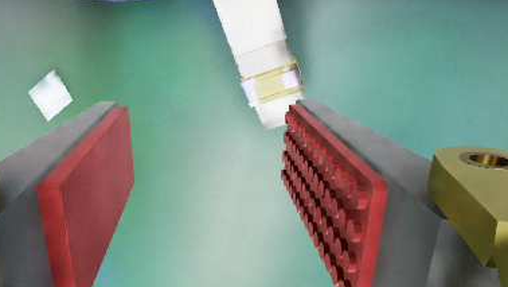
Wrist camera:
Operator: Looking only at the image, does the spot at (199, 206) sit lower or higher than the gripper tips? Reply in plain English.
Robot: In the image, the spot at (199, 206) appears lower than the gripper tips.
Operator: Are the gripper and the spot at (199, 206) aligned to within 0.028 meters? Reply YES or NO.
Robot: NO
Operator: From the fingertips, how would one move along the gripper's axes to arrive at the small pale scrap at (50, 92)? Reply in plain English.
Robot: In the end effector's own frame, reaching the small pale scrap at (50, 92) takes a move of 0.07 meters left, 0.00 meters up and 0.08 meters forward.
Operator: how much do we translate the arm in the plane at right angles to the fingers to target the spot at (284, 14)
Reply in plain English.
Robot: To aim the arm at the spot at (284, 14), jog it 0.03 meters right and 0.03 meters up.
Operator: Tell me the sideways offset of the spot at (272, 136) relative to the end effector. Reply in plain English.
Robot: Measured sideways from the fingers, the position of the spot at (272, 136) is 0.03 meters right.
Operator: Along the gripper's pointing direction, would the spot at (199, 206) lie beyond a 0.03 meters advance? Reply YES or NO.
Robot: YES
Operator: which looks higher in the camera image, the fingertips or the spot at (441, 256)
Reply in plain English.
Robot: The fingertips are higher in the camera image.
